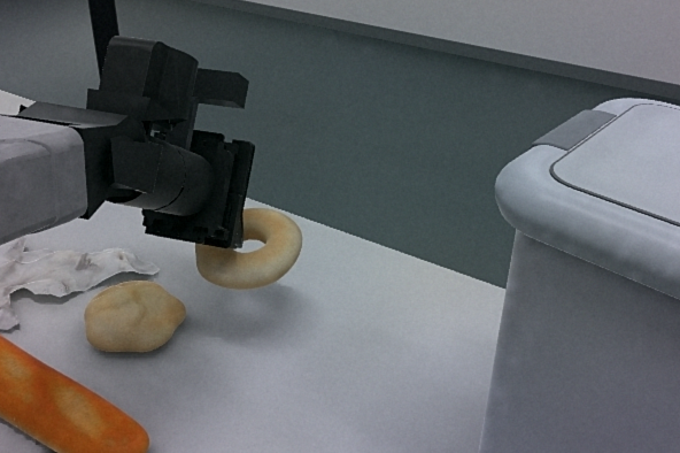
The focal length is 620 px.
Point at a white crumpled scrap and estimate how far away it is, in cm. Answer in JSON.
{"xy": [56, 276], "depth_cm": 72.6}
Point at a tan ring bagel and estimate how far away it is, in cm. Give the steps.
Position in the image: (210, 262)
Edge pixels: (209, 281), (294, 221)
Apparent size = sqrt((294 - 209)**2 + (281 - 221)**2) = 104 px
Physical size ~ 10.5 cm
Depth = focal length * physical size / apparent size = 620 * 10.5 / 104 = 62.6 cm
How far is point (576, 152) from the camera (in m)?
0.33
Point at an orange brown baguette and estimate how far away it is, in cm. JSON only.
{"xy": [29, 391], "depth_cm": 55.0}
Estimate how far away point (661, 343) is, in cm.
28.5
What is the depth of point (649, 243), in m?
0.27
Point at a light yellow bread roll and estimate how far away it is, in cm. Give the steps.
Position in the image: (121, 315)
Edge pixels: (83, 316), (186, 316)
Apparent size = 186 - 83 = 103 px
Physical size ~ 10.4 cm
Depth = focal length * physical size / apparent size = 620 * 10.4 / 103 = 62.6 cm
